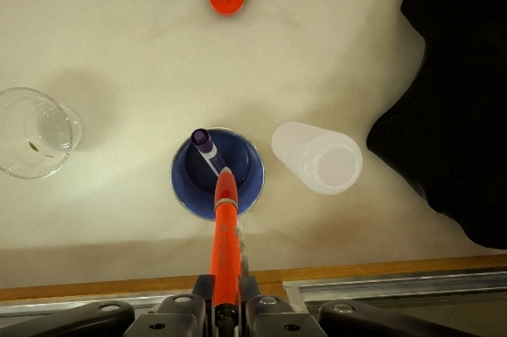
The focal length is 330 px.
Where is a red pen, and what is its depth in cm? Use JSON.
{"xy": [226, 248], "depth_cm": 14.3}
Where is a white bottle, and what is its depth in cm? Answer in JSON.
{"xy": [309, 149], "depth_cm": 26.2}
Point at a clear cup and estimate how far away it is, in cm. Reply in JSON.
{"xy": [6, 127], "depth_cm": 36.3}
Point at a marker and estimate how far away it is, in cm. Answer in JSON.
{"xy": [219, 165], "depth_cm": 36.4}
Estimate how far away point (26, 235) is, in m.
0.43
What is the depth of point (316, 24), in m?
0.39
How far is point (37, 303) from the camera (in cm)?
33.1
